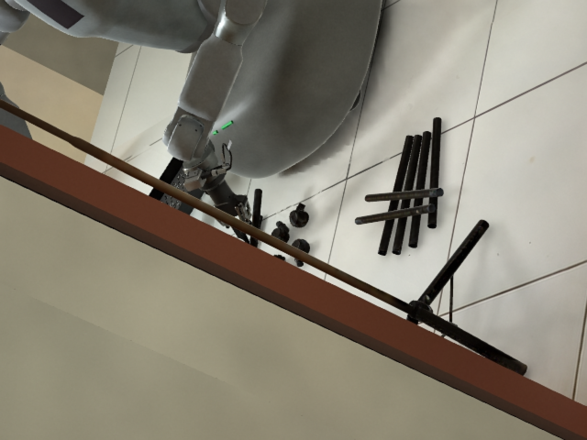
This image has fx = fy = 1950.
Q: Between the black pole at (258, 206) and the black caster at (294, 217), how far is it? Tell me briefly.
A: My estimate is 0.11 m.
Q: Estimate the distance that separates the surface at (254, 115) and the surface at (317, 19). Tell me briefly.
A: That's roughly 0.26 m.
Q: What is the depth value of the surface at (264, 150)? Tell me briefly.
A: The surface at (264, 150) sits about 4.47 m away.
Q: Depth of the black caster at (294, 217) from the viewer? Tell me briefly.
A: Around 4.43 m.
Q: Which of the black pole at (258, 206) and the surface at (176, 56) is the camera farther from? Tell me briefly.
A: The surface at (176, 56), it's more distant.
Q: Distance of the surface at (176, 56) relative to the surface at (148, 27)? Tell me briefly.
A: Around 1.19 m.
